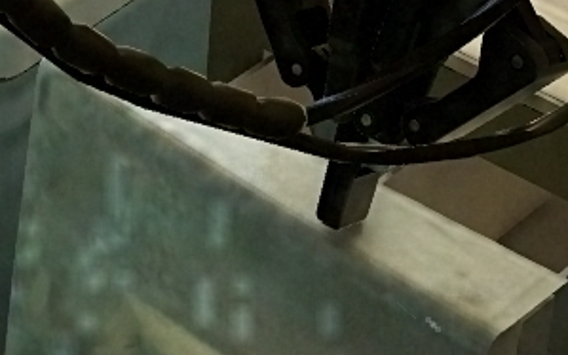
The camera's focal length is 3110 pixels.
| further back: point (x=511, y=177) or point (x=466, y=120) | Point (x=511, y=177). |
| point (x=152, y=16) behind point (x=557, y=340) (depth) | 23.9 cm. |
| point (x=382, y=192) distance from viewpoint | 109.6 cm. |
